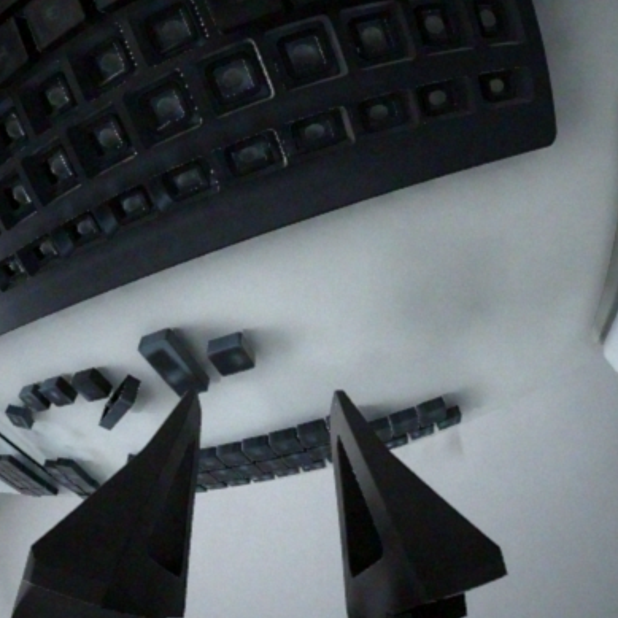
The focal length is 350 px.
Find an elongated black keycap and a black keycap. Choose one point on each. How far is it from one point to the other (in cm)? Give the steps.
Elongated black keycap: at (164, 342), depth ≈ 13.3 cm
Black keycap: at (227, 356), depth ≈ 13.8 cm
Offset across the image ≈ 2.6 cm
Depth offset = 13.8 − 13.3 = 0.5 cm
Distance = √(offset across the image² + depth offset²) = √(2.6² + 0.5²) = 2.6 cm
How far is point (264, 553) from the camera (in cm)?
78.4
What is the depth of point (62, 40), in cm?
6.3
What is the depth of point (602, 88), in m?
0.082
